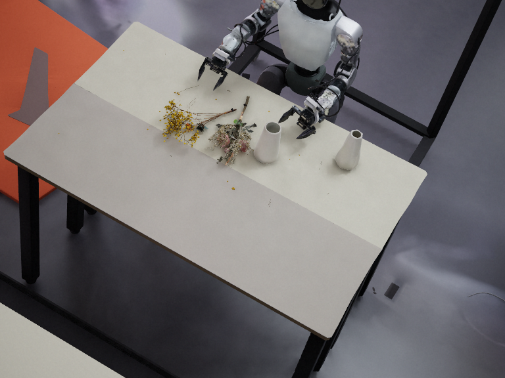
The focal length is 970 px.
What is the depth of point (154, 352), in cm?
360.8
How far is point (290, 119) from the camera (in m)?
3.373
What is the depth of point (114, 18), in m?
4.656
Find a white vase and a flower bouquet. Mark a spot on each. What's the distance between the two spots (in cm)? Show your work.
White vase: at (268, 140), depth: about 315.5 cm
Flower bouquet: at (200, 126), depth: about 325.6 cm
Gap in the image plane: about 23.3 cm
Depth gap = 325.6 - 315.5 = 10.1 cm
Total distance = sqrt(gap in the image plane^2 + depth gap^2) = sqrt(23.3^2 + 10.1^2) = 25.4 cm
